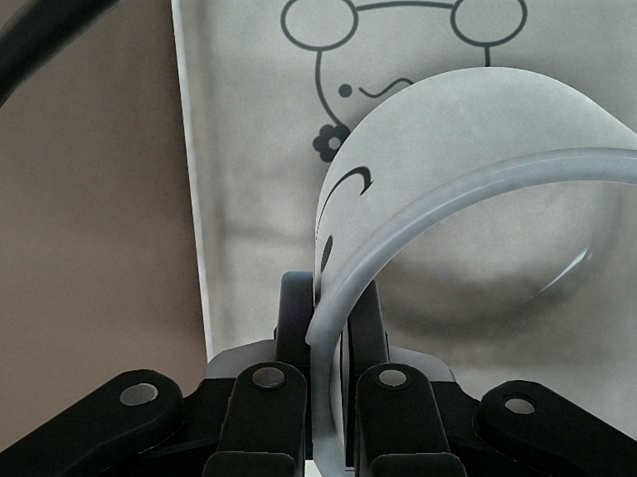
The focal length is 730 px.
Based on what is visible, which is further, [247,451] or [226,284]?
[226,284]

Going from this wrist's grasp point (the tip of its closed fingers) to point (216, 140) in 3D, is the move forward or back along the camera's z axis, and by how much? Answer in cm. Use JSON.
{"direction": "forward", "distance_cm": 4.2}

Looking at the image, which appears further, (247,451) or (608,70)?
(608,70)

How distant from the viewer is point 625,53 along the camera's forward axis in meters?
0.199

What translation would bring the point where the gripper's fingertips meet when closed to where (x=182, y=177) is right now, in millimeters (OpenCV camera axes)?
(-41, -33, 51)

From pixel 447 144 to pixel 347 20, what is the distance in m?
0.068

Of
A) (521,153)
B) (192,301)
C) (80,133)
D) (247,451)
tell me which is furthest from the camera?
(192,301)

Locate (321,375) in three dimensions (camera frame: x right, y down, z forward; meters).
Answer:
(0.001, 0.025, 0.132)

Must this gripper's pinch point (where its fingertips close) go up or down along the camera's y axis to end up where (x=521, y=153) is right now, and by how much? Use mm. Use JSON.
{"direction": "up", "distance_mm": 30}

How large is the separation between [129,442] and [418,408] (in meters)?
0.043

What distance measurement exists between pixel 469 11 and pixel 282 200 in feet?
0.242

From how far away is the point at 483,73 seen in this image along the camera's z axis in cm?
17.7

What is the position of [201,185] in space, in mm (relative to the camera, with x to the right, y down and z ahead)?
(-32, -14, 199)

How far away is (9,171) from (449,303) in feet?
0.449

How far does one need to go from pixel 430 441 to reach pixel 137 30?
0.461ft

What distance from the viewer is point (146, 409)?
0.350 ft

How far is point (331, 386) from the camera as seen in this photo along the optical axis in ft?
0.479

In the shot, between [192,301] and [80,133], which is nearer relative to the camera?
[80,133]

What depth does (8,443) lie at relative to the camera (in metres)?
0.250

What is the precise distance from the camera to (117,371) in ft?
0.786

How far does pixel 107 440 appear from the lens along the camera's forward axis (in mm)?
102

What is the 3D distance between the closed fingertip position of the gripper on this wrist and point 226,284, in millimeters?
67

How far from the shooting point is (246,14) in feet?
0.626

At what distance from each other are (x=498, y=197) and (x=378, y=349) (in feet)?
0.315

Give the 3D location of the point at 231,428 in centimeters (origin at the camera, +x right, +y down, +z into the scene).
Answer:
(-1.3, 2.8, 10.5)

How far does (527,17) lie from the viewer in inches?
7.62

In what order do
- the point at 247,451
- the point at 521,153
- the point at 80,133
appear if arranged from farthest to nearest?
the point at 80,133 > the point at 521,153 > the point at 247,451
